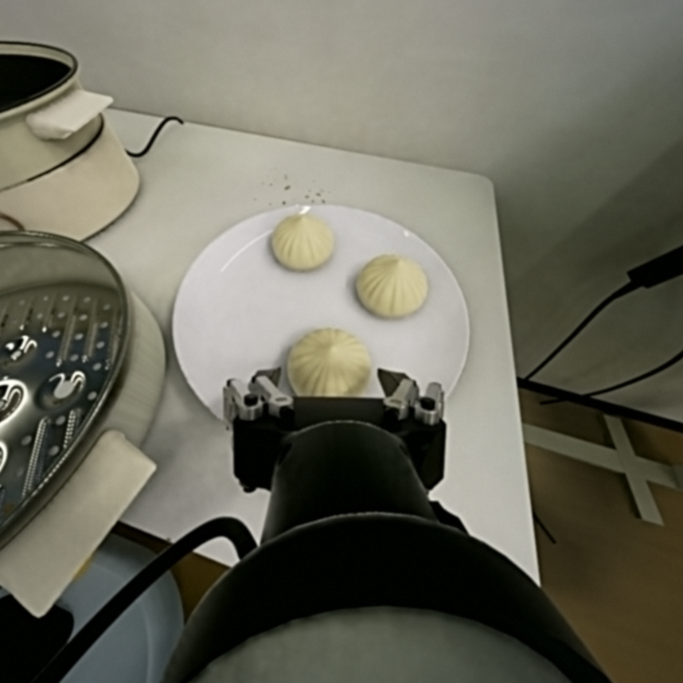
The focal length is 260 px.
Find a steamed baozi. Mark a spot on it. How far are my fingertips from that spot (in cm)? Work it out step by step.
Where the fingertips would meet: at (329, 372), depth ≈ 23.4 cm
Steamed baozi: at (326, 359), depth ≈ 21.6 cm
Forward = object depth - fingertip depth = 21.6 - 23.4 = -1.8 cm
Right of the fingertips ≈ -0.2 cm
Down from the fingertips ≈ -1.3 cm
Straight-line distance = √(forward² + right² + down²) = √((-1.8)² + (-0.2)² + (-1.3)²) = 2.2 cm
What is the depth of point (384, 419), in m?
0.12
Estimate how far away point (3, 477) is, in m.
0.21
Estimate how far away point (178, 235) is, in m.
0.37
